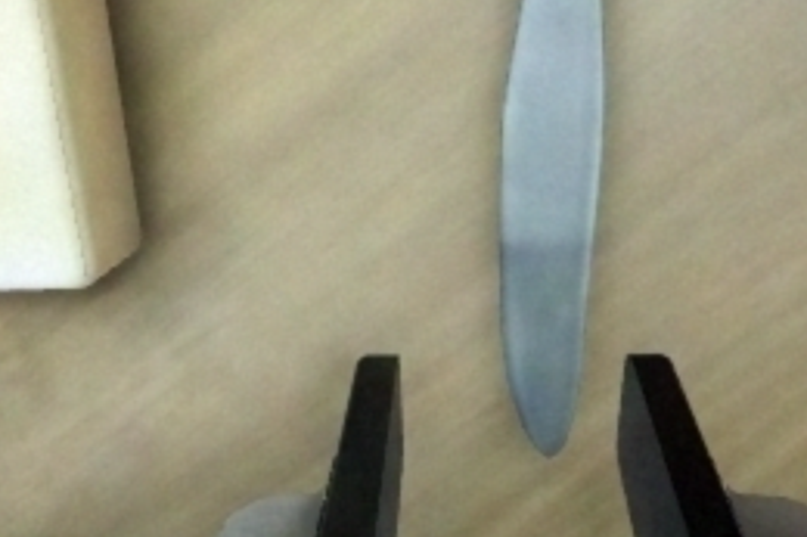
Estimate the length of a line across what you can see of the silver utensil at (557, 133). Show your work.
True size ≈ 2.0 cm
Edges: (500, 133), (605, 133)
Apparent size = 605 − 500 = 105 px
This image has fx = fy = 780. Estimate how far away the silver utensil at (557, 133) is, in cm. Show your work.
Distance from the camera = focal length × true size ÷ apparent size = 780 × 2.0 ÷ 105 = 14.9 cm
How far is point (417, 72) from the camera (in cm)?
15.2
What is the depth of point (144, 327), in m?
0.169
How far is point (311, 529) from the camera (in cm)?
9.0
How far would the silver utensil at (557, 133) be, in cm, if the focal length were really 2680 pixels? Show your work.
Distance from the camera = focal length × true size ÷ apparent size = 2680 × 2.0 ÷ 105 = 51.0 cm
